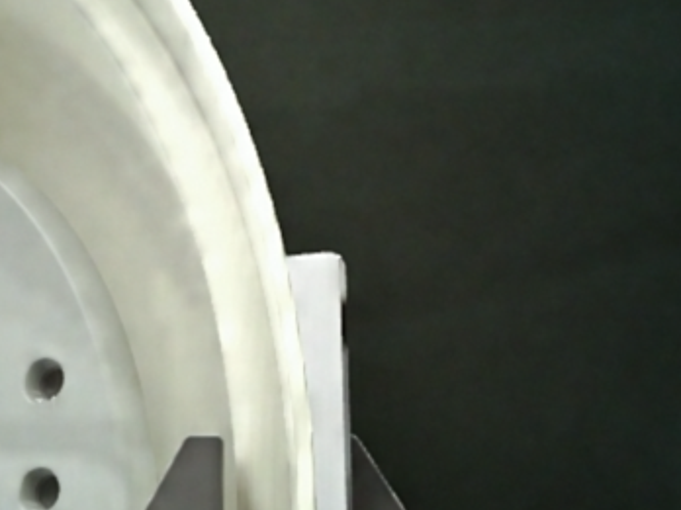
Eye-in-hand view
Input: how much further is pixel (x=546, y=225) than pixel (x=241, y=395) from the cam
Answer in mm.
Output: 59
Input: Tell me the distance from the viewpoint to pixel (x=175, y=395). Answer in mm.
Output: 178
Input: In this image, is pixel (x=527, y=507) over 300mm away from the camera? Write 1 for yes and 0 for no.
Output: 0
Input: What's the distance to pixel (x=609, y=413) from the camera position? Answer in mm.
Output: 183
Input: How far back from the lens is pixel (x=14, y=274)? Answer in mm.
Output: 185
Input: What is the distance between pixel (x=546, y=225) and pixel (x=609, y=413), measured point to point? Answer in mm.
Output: 29
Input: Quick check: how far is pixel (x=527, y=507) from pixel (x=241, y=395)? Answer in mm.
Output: 64
